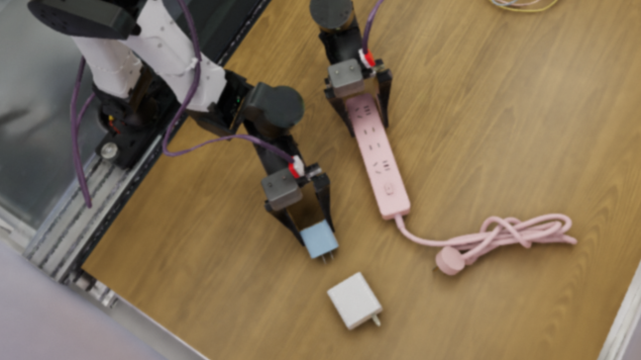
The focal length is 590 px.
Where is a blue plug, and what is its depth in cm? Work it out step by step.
Location: (322, 244)
Edge pixels: (308, 249), (334, 237)
Size in the image = √((334 - 308)² + (249 - 237)²) = 29 px
Physical size ≈ 4.2 cm
Depth = focal length × physical size / size in the image = 590 × 4.2 / 29 = 85.4 cm
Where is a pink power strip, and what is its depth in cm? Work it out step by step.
Location: (386, 185)
Edge pixels: (365, 166), (394, 157)
Size in the image = √((394 - 365)² + (166 - 157)²) = 30 px
Physical size ≈ 4.5 cm
Depth = focal length × physical size / size in the image = 590 × 4.5 / 30 = 88.5 cm
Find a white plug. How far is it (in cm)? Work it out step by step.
Location: (347, 296)
Edge pixels: (342, 280), (366, 320)
Size in the image = √((366 - 342)² + (320 - 280)²) = 47 px
Physical size ≈ 6.1 cm
Depth = focal length × physical size / size in the image = 590 × 6.1 / 47 = 76.6 cm
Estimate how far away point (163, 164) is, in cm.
100.1
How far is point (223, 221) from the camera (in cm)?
93.4
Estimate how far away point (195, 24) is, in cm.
110.9
